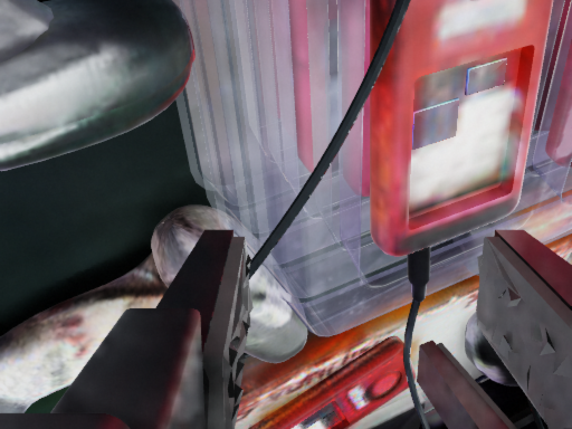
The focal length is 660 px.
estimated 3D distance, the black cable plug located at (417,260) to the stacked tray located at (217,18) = 10 cm
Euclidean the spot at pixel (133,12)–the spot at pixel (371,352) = 26 cm
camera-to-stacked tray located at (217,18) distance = 17 cm
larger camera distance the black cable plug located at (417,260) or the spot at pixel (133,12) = the black cable plug located at (417,260)
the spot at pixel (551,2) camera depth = 17 cm
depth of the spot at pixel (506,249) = 9 cm
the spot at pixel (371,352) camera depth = 38 cm
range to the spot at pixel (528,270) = 9 cm
